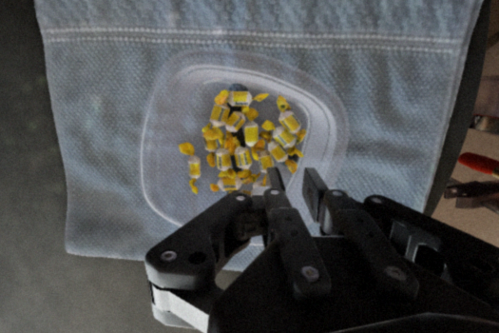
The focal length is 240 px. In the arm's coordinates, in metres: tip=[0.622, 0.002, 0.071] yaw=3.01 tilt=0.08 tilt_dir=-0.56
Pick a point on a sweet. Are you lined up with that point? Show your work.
Sweet: pixel (241, 97)
Spot straight below the gripper: (281, 149)
Gap right in the image ≈ -0.042 m
Gap up in the image ≈ 0.051 m
Image right, in the arm's axes = (cos(yaw), sin(yaw)) = (cos(3.01), sin(3.01)) = (-0.991, 0.131)
Image up, in the arm's axes = (-sin(yaw), cos(yaw)) = (-0.131, -0.991)
Move = gap right * image right + gap up * image up = -0.042 * (-0.991, 0.131) + 0.051 * (-0.131, -0.991) = (0.035, -0.056) m
Goal = tip + move = (0.622, 0.002) + (0.035, -0.056) = (0.657, -0.054) m
Distance to move = sqrt(0.035^2 + (-0.056)^2) = 0.066 m
Lined up (within 0.02 m)? 0.066 >= 0.02, so no
